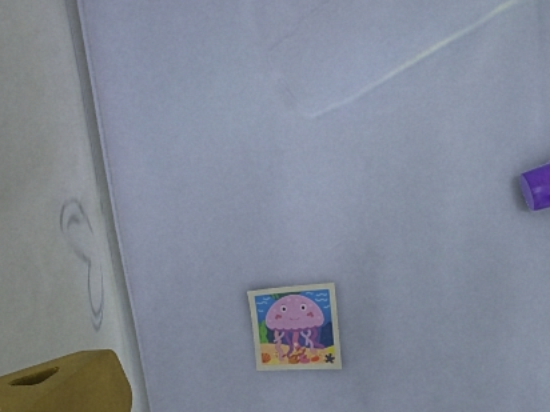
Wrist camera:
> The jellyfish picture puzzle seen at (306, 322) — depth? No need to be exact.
It's about 40 centimeters away.
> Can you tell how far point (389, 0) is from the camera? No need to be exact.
Around 39 centimeters.
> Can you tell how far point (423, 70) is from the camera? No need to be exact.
The camera is 38 centimeters from point (423, 70).
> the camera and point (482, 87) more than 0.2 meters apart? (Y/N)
Y
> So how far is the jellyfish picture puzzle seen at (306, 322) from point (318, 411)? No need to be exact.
7 centimeters
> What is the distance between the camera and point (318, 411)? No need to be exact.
It's roughly 41 centimeters from the lens.
